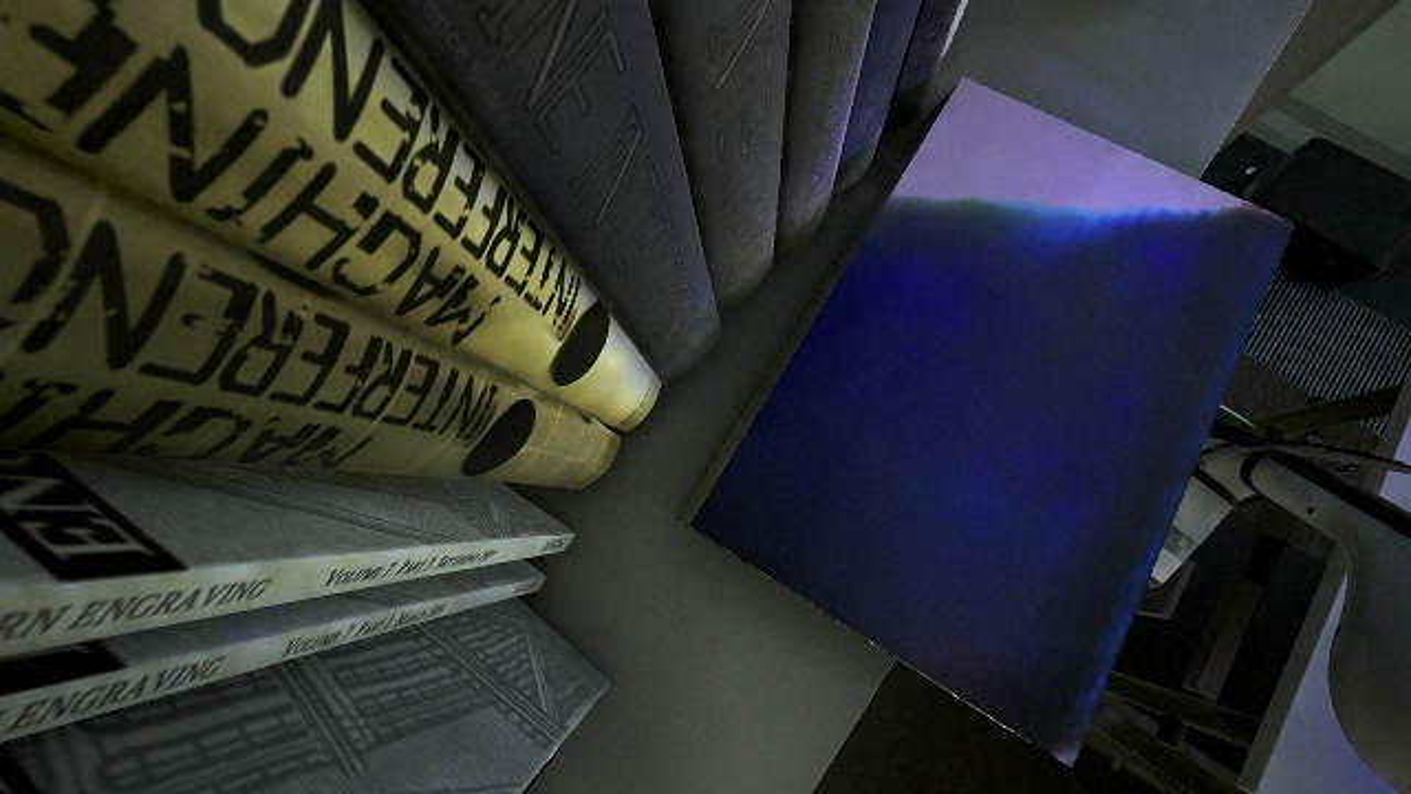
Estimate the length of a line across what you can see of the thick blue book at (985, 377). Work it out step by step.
True span ~ 14.9 cm
Edges: (823, 280), (1183, 496)
Apparent span = sqrt((1183 - 823)**2 + (496 - 280)**2) = 420 px
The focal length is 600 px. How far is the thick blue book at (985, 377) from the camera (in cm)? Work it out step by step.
Depth = focal length * true span / apparent span = 600 * 14.9 / 420 = 21.3 cm
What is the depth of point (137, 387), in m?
0.064
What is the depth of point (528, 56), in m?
0.079
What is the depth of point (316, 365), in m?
0.084
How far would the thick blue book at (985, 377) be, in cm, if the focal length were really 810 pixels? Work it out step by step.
Depth = focal length * true span / apparent span = 810 * 14.9 / 420 = 28.7 cm
